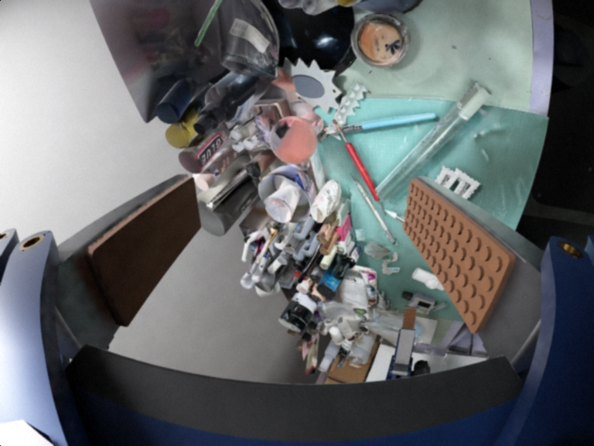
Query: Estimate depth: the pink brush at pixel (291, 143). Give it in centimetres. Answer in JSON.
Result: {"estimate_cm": 24.1}
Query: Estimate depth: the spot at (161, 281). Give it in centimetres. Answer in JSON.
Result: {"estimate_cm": 40.2}
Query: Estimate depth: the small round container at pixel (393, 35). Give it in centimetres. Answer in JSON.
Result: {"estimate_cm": 16.7}
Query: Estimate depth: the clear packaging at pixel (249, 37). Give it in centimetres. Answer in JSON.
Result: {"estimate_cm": 21.5}
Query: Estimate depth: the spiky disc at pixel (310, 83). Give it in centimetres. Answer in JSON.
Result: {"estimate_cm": 26.7}
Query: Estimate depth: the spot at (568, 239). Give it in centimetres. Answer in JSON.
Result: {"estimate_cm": 67.1}
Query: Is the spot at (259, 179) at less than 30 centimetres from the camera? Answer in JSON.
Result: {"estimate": false}
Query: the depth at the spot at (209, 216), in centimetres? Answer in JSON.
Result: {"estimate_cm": 35.2}
